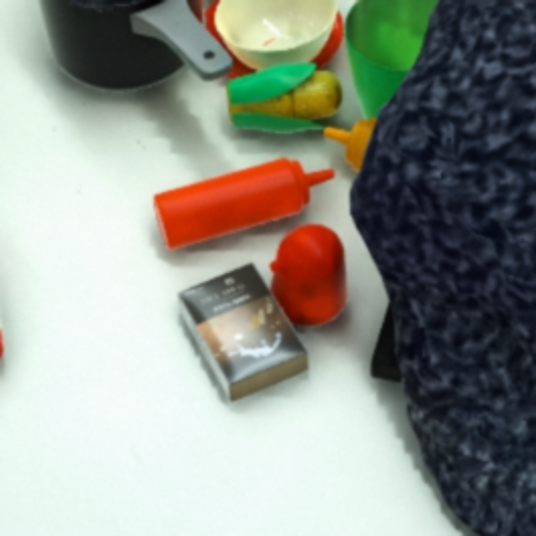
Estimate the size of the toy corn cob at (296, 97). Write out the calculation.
True size: about 7.2 cm
Opposite edges: (228, 105), (341, 92)
Size in pixels = sqrt((341 - 228)^2 + (105 - 92)^2) = 114 px
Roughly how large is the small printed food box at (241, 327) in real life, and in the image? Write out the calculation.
True size: about 7.5 cm
Opposite edges: (214, 279), (273, 384)
Size in pixels = sqrt((273 - 214)^2 + (384 - 279)^2) = 120 px
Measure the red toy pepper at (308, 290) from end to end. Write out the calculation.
True size: about 6.3 cm
Opposite edges: (308, 225), (308, 327)
Size in pixels = 327 - 225 = 102 px
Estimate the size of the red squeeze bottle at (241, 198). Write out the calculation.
True size: about 11.6 cm
Opposite edges: (157, 223), (333, 173)
Size in pixels = sqrt((333 - 157)^2 + (223 - 173)^2) = 183 px
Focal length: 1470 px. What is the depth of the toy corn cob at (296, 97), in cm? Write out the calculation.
Depth = focal length * true size / size in pixels = 1470 * 7.2 / 114 = 92.8 cm
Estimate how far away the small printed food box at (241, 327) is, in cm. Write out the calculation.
Depth = focal length * true size / size in pixels = 1470 * 7.5 / 120 = 91.9 cm
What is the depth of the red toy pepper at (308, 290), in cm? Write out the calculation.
Depth = focal length * true size / size in pixels = 1470 * 6.3 / 102 = 90.8 cm
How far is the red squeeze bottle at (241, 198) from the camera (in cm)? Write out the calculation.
Depth = focal length * true size / size in pixels = 1470 * 11.6 / 183 = 93.2 cm
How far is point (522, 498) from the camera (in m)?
0.760
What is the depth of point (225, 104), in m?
0.986
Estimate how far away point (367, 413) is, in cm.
84.0
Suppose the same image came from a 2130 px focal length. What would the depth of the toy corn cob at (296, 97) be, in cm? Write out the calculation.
Depth = focal length * true size / size in pixels = 2130 * 7.2 / 114 = 134.5 cm
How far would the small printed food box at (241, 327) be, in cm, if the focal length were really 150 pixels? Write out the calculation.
Depth = focal length * true size / size in pixels = 150 * 7.5 / 120 = 9.4 cm
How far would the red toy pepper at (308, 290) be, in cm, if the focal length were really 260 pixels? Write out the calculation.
Depth = focal length * true size / size in pixels = 260 * 6.3 / 102 = 16.1 cm
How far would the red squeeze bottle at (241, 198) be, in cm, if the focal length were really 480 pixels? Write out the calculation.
Depth = focal length * true size / size in pixels = 480 * 11.6 / 183 = 30.4 cm
